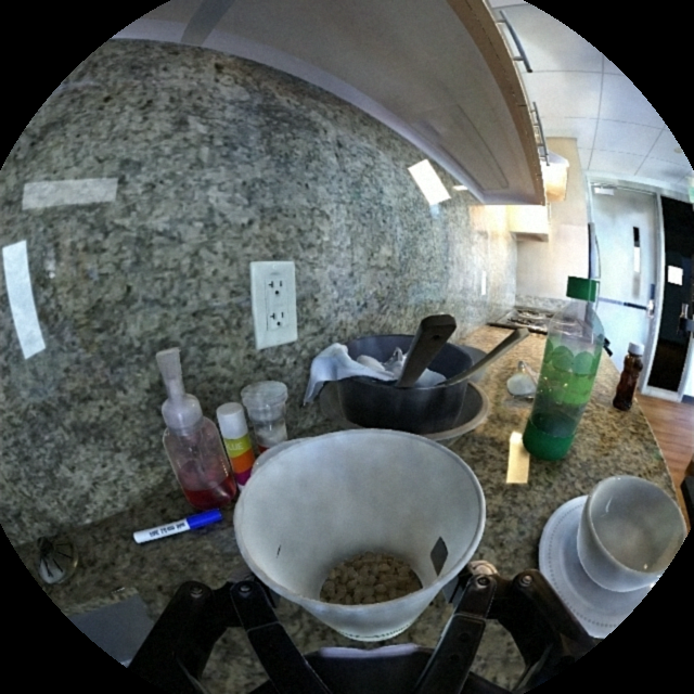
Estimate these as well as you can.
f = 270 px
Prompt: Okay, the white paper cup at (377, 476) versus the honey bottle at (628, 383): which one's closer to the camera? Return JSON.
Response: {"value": "white paper cup"}

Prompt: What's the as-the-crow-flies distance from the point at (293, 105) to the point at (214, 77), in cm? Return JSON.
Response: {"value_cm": 13.2}

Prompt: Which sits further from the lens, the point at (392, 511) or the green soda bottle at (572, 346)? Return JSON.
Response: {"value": "green soda bottle at (572, 346)"}

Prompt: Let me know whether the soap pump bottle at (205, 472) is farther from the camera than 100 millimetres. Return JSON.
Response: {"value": true}

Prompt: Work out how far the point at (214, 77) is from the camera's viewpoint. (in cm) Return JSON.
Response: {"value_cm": 18.5}

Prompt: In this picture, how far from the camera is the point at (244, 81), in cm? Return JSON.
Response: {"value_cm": 21.5}

